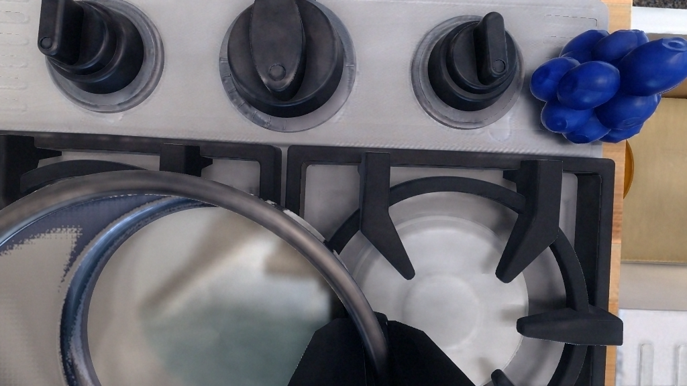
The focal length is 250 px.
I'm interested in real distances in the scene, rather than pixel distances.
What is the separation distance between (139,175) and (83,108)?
10.3 centimetres

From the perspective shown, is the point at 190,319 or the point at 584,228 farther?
the point at 584,228

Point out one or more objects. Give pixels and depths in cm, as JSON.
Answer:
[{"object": "stove knob", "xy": [110, 47], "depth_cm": 9.8}]

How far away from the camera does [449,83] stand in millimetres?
103

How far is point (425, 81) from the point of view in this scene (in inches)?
4.35

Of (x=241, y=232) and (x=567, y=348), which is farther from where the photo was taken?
(x=567, y=348)

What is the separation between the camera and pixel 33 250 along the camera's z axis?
5.7 cm

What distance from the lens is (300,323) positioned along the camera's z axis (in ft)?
0.25

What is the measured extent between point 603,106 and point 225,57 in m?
0.15

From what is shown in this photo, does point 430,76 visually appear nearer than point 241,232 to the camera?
No

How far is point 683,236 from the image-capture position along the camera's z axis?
0.22 m

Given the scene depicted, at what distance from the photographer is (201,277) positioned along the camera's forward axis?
0.08 m

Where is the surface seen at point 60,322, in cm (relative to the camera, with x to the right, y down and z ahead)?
(-8.1, 3.7, 7.3)

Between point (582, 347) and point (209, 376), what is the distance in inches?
5.41

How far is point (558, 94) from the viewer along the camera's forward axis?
0.324 feet

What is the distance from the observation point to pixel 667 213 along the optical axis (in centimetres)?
22.3

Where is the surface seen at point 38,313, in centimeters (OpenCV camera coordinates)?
(-8.0, 3.2, 6.7)

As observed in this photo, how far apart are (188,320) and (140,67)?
0.344 ft
